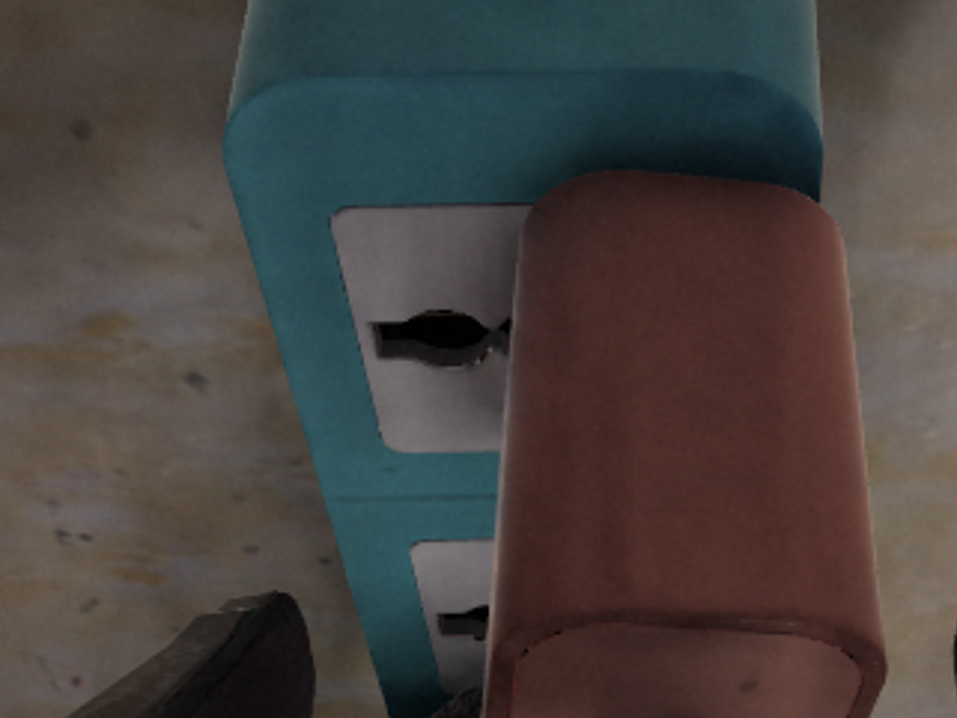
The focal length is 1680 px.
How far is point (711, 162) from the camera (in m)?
0.137
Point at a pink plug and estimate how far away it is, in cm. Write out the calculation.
Position in the image: (728, 710)
Edge pixels: (489, 599), (882, 627)
Apparent size = √((882 − 489)² + (627 − 599)²) = 394 px
Real size ≈ 2.7 cm
Distance = focal length × real size / apparent size = 1680 × 2.7 / 394 = 11.5 cm
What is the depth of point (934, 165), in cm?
18.1
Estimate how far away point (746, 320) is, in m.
0.127
